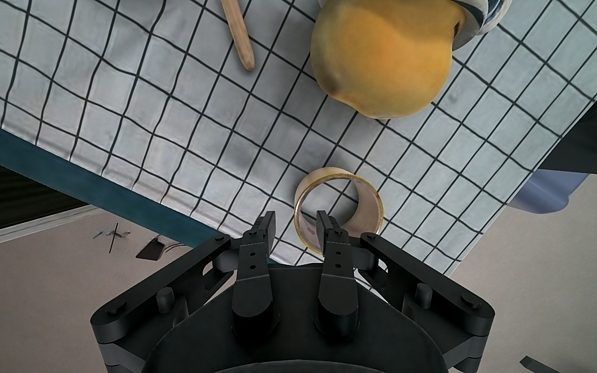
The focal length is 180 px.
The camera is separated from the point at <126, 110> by 7.9 in.
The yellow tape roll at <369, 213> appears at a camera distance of 7.6 in.
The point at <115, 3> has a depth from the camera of 7.0 in.
